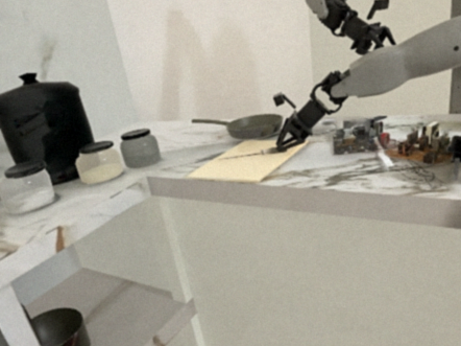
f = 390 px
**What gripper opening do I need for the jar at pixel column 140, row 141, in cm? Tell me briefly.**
11.1 centimeters

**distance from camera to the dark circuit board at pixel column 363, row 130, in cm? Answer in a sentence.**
It's 111.9 centimeters away.

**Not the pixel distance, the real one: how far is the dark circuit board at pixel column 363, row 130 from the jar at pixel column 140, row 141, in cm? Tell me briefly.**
Roughly 65.4 centimeters in a straight line.

